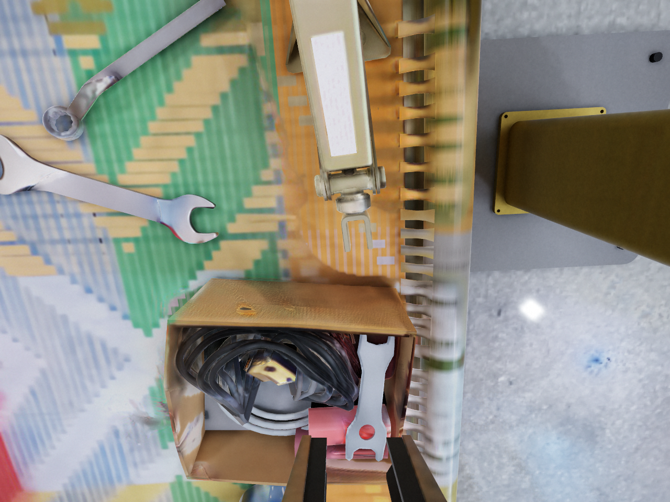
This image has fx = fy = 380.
### Looking at this photo, what's the depth of the large silver open-end spanner seen at (x=26, y=178) (inches)?
Approx. 12.6 in.

### How far ahead of your fingertips is the beige metal scissor jack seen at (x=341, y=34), counting only the way the gripper faces (inches)?
Approx. 0.3 in.

### to reach the large silver open-end spanner seen at (x=26, y=178) do the jaws go right?
No.

### Which is nearer the fingertip pads, the yellow plug block or the silver ring spanner seen at (x=116, y=70)?
The yellow plug block.

### For the fingertips, which is closer: pixel (x=127, y=70) or the black coiled cable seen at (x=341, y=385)?
The black coiled cable.

### Which way to the flat silver wrench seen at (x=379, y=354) from the tool tip, left or right?
Right.

